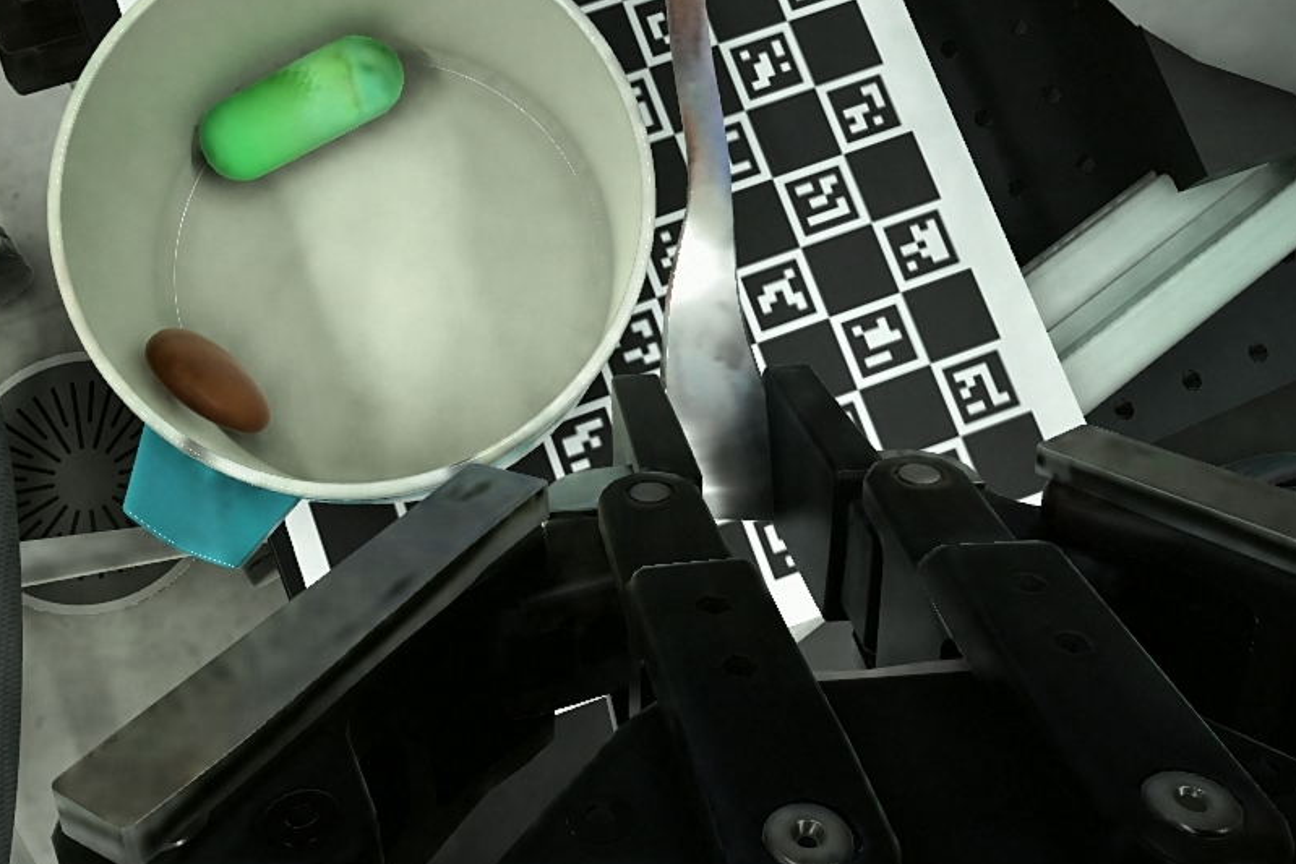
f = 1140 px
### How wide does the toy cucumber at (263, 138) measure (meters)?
0.021 meters

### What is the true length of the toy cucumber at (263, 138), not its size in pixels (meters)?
0.053 meters

